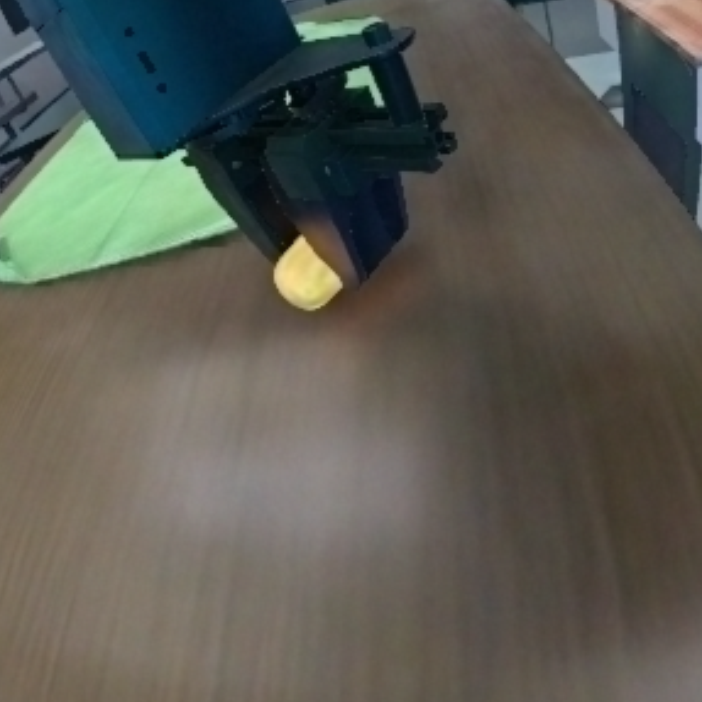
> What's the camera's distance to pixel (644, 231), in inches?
About 5.4 in
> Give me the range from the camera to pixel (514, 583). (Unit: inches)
About 3.7 in
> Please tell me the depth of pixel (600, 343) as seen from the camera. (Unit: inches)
About 4.8 in
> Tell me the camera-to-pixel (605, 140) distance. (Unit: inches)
About 6.7 in
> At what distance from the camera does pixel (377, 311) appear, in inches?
About 6.0 in
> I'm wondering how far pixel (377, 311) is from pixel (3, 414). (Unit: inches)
About 5.7 in
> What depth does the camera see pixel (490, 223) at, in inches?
About 6.4 in
